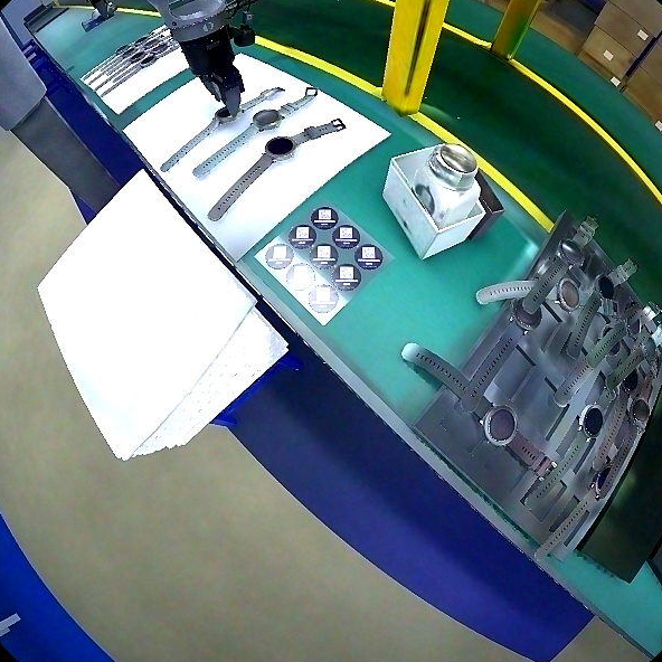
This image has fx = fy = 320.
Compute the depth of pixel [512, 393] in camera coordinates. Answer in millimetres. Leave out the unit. 333
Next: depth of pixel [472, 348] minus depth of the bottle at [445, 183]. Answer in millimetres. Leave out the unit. 80
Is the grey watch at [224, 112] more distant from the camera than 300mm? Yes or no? yes
